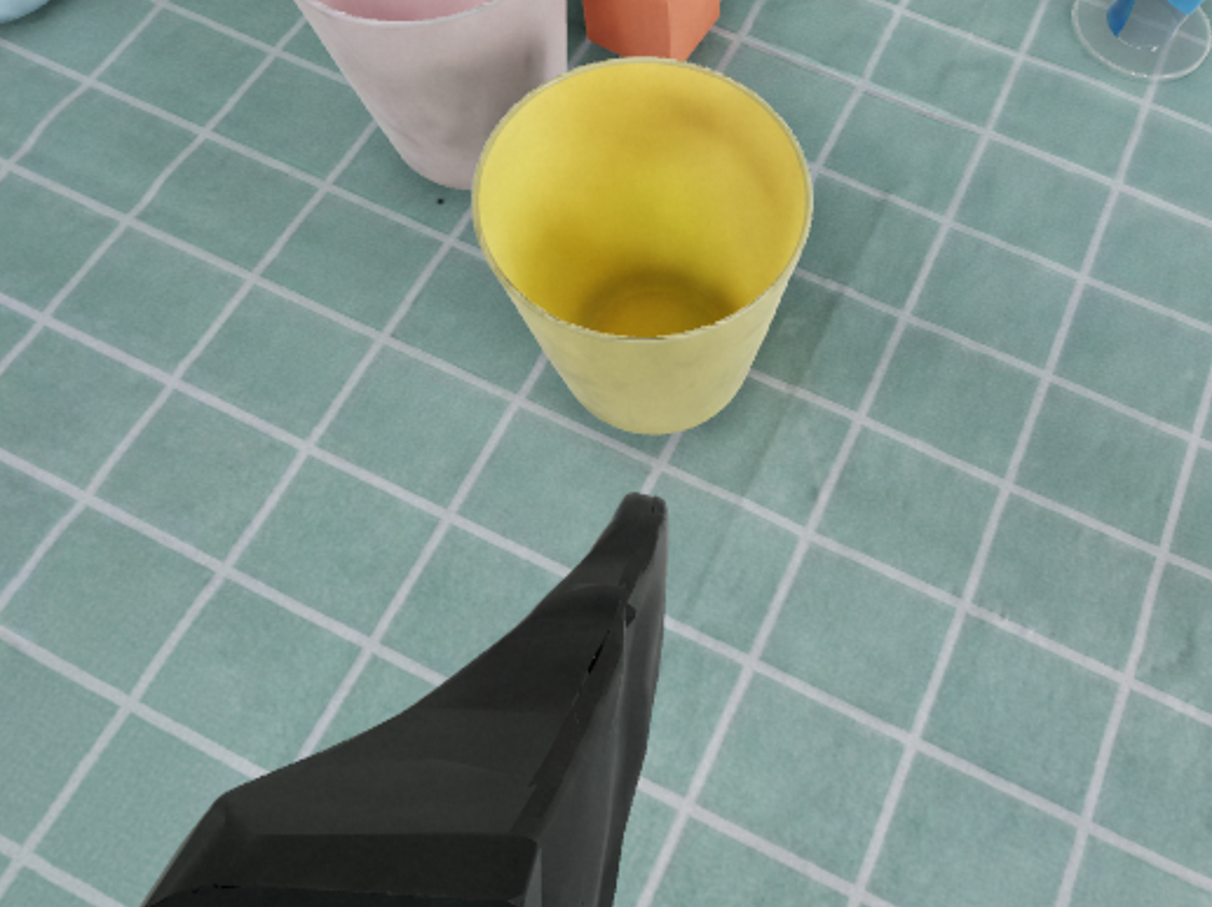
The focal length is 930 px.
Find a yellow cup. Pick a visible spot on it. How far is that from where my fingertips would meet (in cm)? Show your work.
Where the fingertips would meet: at (1069, 578), depth ~ 12.1 cm
Yellow cup: at (662, 303), depth ~ 28.8 cm
Forward = object depth - fingertip depth = 28.8 - 12.1 = 16.7 cm
Right of the fingertips ~ -6.5 cm
Down from the fingertips ~ -5.5 cm
Distance = sqrt(forward**2 + right**2 + down**2) = sqrt(16.7**2 + (-6.5)**2 + (-5.5)**2) = 18.7 cm
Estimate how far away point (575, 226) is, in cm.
25.9
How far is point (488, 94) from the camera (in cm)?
25.5
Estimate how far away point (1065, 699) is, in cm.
25.0
